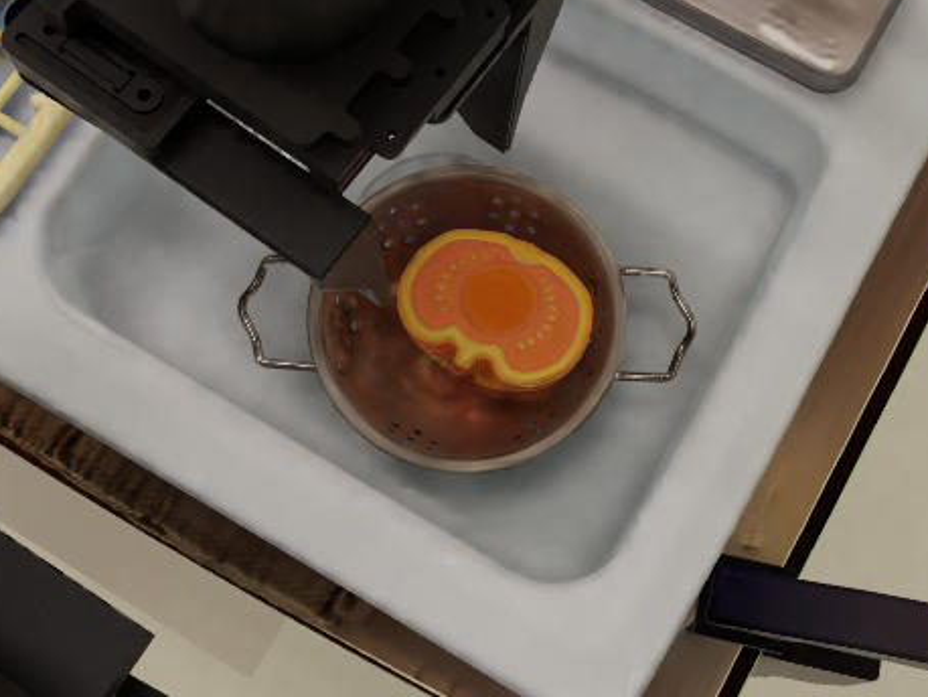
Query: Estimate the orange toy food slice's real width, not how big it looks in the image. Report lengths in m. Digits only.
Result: 0.063
